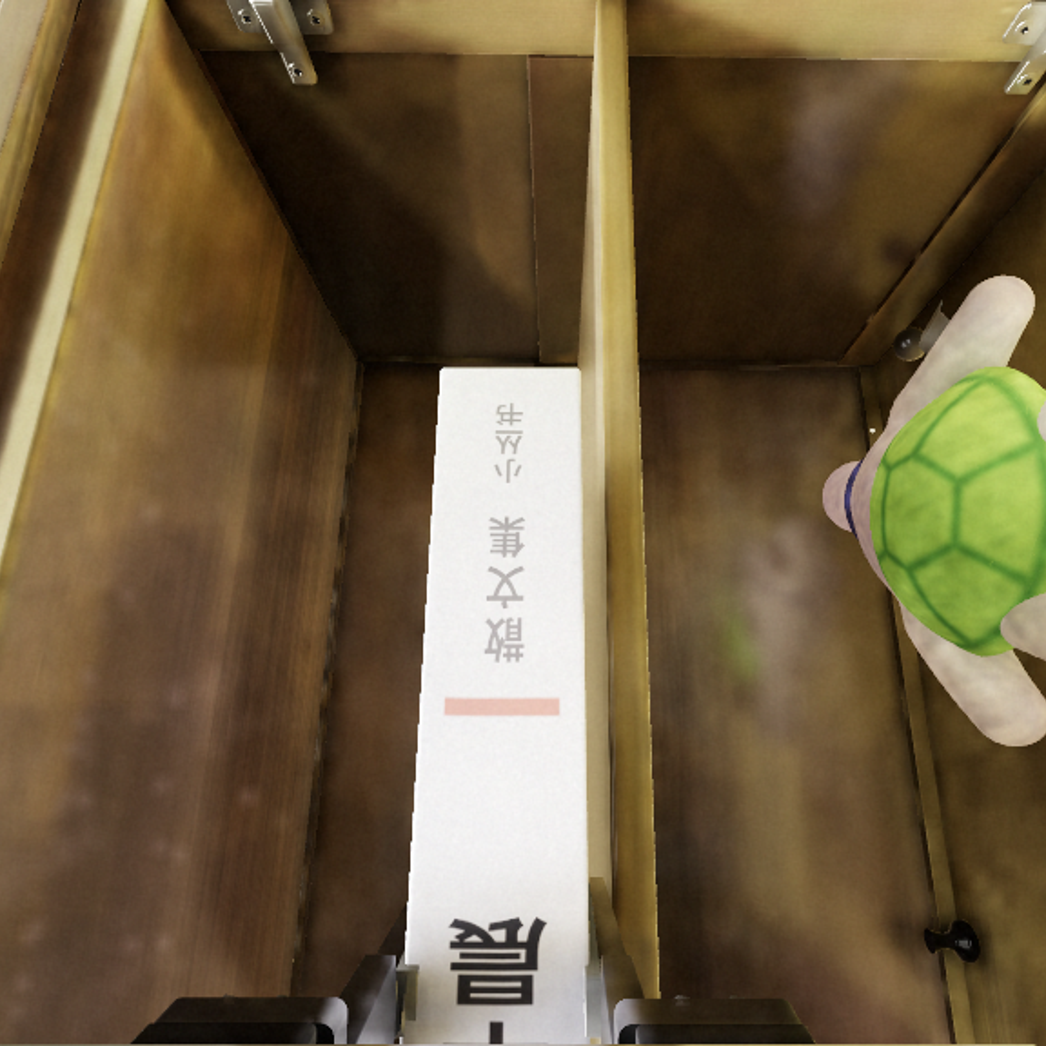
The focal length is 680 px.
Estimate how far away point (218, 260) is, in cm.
36.6
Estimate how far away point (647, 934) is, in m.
0.196
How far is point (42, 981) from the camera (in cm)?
24.4
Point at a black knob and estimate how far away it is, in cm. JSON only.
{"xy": [965, 950], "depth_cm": 46.0}
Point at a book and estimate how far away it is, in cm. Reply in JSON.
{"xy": [489, 985], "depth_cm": 13.1}
